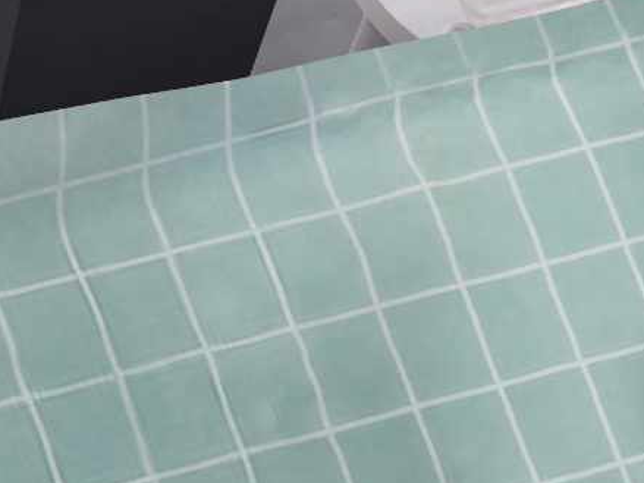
Q: the depth at the surface at column 6, row 427? Answer in a sentence.
A: I'd say 1.44 meters.
Q: 2 meters: is the surface at column 483, row 172 farther than that from the camera?
A: No.
Q: Please report the distance between the lens and the surface at column 55, row 404. Tell me briefly.
A: Looks like 1.45 meters.
Q: Does the surface at column 586, row 297 sit beyond the 0.9 meters mark from the camera?
A: Yes.
Q: How far away does the surface at column 162, row 382 sit from the point where this was shot? Tell me briefly.
A: 1.46 meters, roughly.
Q: Depth of the surface at column 502, row 131 from the viewer? Answer in a sentence.
A: I'd estimate 1.54 meters.
Q: please estimate depth for the surface at column 25, row 454
Tell me briefly.
A: About 1.44 meters from the camera.
